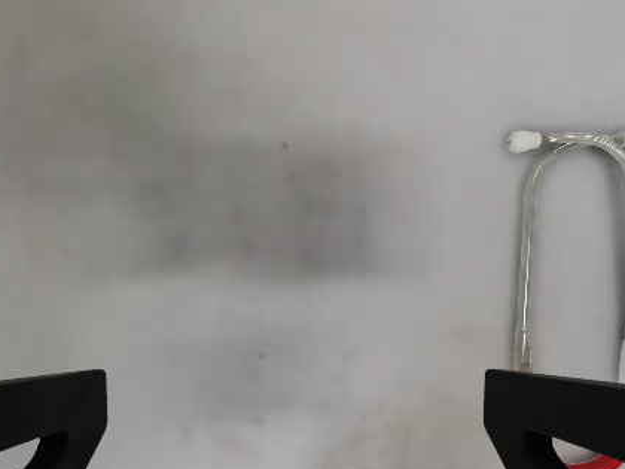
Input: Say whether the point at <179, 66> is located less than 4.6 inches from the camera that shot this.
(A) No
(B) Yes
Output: A
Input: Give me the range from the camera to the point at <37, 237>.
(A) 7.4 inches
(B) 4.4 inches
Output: A
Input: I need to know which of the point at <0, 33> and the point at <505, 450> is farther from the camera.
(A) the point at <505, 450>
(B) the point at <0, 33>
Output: B
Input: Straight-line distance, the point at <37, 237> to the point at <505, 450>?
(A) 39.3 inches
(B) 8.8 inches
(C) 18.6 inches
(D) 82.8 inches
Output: B
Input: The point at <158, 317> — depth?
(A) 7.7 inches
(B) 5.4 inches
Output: A
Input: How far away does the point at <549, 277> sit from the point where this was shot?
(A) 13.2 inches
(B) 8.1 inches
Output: B
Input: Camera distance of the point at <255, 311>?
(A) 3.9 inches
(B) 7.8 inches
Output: B
